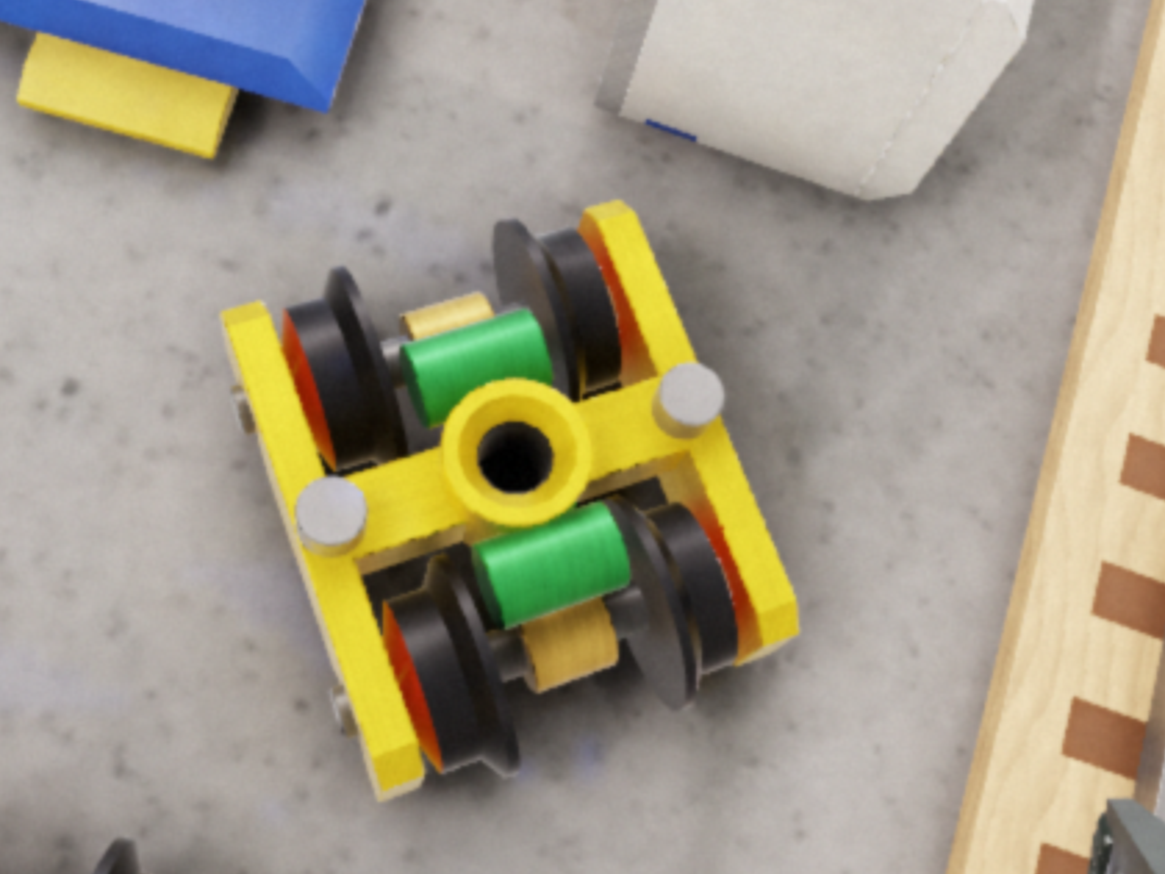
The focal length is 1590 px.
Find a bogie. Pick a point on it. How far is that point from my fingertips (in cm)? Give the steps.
Where the fingertips would meet: pixel (516, 855), depth ≈ 10.6 cm
Bogie: pixel (459, 359), depth ≈ 21.0 cm
Forward = object depth - fingertip depth = 21.0 - 10.6 = 10.4 cm
Right of the fingertips ≈ -1.7 cm
Down from the fingertips ≈ -3.6 cm
Distance = sqrt(forward^2 + right^2 + down^2) = sqrt(10.4^2 + (-1.7)^2 + (-3.6)^2) = 11.1 cm
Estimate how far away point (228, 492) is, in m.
0.231
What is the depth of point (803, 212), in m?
0.264
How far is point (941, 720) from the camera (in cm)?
24.0
